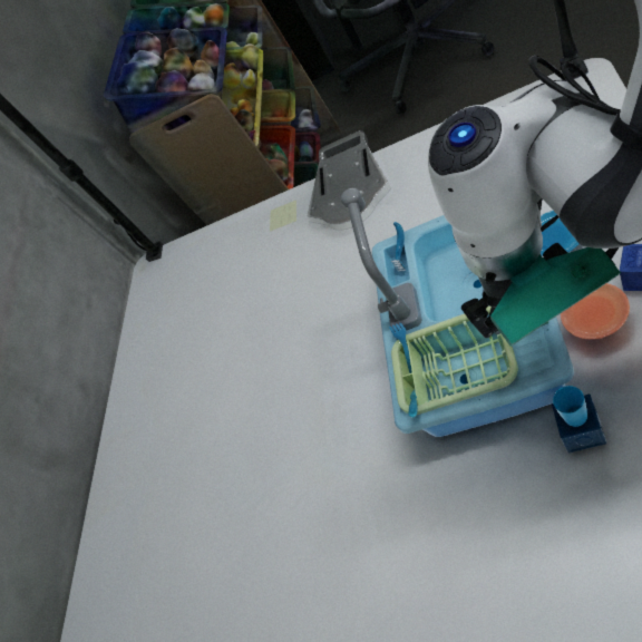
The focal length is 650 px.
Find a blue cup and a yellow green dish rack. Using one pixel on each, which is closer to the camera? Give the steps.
Blue cup: at (565, 405), depth ≈ 88.5 cm
Yellow green dish rack: at (408, 383), depth ≈ 100.1 cm
Compare the depths: 88.5 < 100.1
Answer: blue cup
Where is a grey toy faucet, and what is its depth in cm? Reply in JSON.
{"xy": [399, 310], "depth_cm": 101.3}
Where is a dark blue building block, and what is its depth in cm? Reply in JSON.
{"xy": [574, 441], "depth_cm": 89.1}
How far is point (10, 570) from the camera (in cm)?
108.1
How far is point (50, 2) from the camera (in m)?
1.920
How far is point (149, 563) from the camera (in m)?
1.129
